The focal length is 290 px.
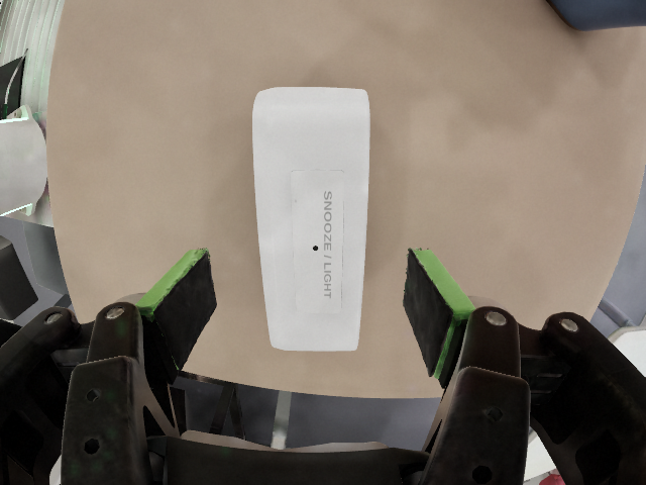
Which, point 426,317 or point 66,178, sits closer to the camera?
point 426,317

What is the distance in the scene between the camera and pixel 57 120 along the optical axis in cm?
15.4

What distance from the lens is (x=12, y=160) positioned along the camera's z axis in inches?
8.42

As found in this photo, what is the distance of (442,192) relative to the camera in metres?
0.181

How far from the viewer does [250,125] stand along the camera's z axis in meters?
0.166

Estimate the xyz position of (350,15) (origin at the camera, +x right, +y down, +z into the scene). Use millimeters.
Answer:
(17, -141, 138)

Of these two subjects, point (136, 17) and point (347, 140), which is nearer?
point (347, 140)

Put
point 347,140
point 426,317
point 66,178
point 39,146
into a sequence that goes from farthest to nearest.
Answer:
point 39,146 > point 66,178 > point 347,140 > point 426,317

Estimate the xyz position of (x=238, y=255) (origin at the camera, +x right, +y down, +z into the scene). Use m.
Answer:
(-0.060, 0.009, 0.199)

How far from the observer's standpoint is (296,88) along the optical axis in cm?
10.7

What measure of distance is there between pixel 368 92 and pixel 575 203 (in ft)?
0.666

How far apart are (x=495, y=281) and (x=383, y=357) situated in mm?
117

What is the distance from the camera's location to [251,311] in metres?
0.217

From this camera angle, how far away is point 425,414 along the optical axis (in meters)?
1.589

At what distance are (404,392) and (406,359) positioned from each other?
51 millimetres

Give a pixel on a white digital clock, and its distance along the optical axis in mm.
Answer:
(288,153), 107 mm

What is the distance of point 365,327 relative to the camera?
0.222 meters

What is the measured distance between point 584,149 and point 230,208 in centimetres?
29.2
